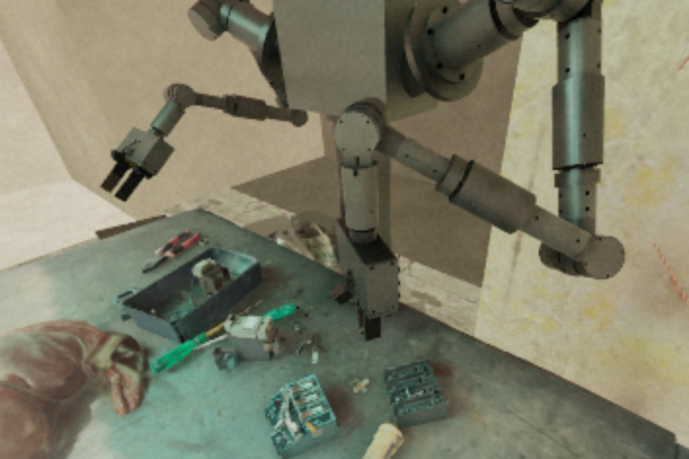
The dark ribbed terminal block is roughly 0.072 m across.
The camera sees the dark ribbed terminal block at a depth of 0.495 m.
